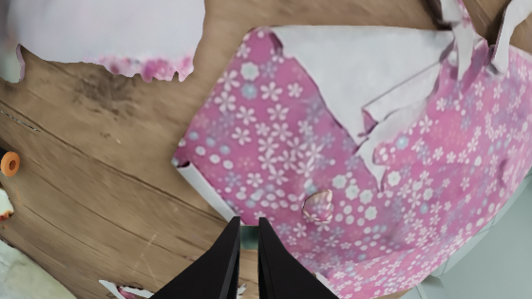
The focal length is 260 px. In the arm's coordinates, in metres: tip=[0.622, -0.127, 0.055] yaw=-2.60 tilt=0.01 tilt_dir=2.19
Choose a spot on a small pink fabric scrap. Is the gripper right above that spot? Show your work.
Small pink fabric scrap: at (318, 206)
Spot straight below the gripper: (250, 185)
Offset right in the image ≈ 0.041 m
Offset up in the image ≈ -0.012 m
Image right, in the arm's axes = (cos(yaw), sin(yaw)) = (cos(-2.60), sin(-2.60)) = (-0.857, -0.516)
Image up, in the arm's axes = (-sin(yaw), cos(yaw)) = (0.516, -0.857)
Move = offset right · image right + offset up · image up = 0.041 · (-0.857, -0.516) + (-0.012) · (0.516, -0.857) = (-0.041, -0.011) m
Goal = tip + move = (0.622, -0.127) + (-0.041, -0.011) = (0.581, -0.138) m
Length of the move = √((-0.041)² + (-0.011)²) = 0.042 m
Lined up (within 0.02 m)? 0.042 ≥ 0.02, so no
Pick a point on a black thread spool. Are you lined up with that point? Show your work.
Black thread spool: at (11, 163)
Spot straight below the gripper: (250, 185)
Offset right in the image ≈ -0.186 m
Offset up in the image ≈ 0.008 m
Image right, in the arm's axes = (cos(yaw), sin(yaw)) = (cos(-2.60), sin(-2.60)) = (-0.857, -0.516)
Image up, in the arm's axes = (-sin(yaw), cos(yaw)) = (0.516, -0.857)
Move = offset right · image right + offset up · image up = -0.186 · (-0.857, -0.516) + 0.008 · (0.516, -0.857) = (0.164, 0.089) m
Goal = tip + move = (0.622, -0.127) + (0.164, 0.089) = (0.786, -0.038) m
Length of the move = √(0.164² + 0.089²) = 0.187 m
Lined up (within 0.02 m)? 0.187 ≥ 0.02, so no
